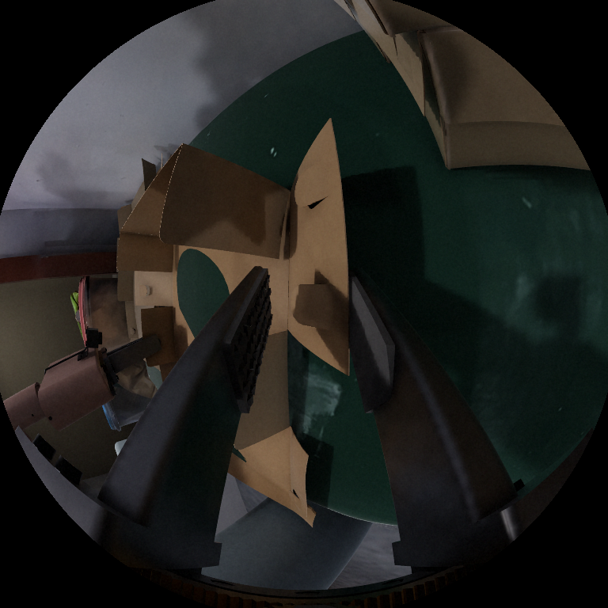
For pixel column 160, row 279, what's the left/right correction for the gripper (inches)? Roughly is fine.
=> 9in left.
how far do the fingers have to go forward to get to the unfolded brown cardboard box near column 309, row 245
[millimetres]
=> Around 26mm.
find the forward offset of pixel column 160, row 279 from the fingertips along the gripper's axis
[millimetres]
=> Around 199mm.
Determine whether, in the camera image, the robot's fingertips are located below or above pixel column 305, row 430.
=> Above.
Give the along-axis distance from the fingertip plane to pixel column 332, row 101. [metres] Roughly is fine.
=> Around 0.10m.
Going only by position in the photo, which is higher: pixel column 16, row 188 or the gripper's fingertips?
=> Pixel column 16, row 188.
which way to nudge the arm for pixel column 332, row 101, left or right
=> Right.
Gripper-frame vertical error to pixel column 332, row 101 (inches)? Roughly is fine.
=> 5in up.
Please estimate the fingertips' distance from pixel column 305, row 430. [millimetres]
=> Around 132mm.
